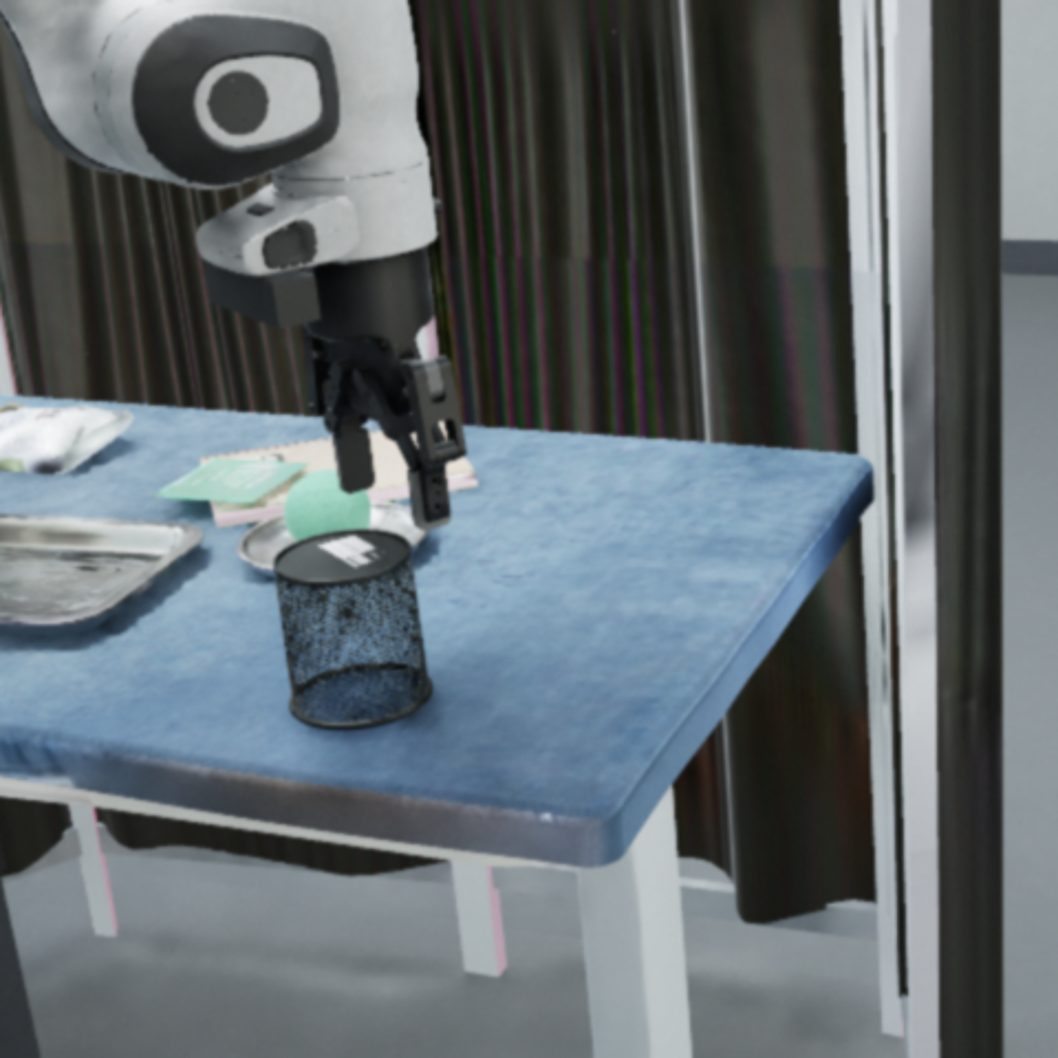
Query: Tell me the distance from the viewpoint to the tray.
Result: Measured from the camera, the tray is 4.7 ft away.
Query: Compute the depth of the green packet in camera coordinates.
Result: The green packet lies at roughly 5.1 ft from the camera.
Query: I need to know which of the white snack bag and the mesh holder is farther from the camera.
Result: For the white snack bag versus the mesh holder, the deeper object is the white snack bag.
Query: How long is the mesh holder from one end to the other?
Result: From one end to the other, the mesh holder is roughly 0.4 ft.
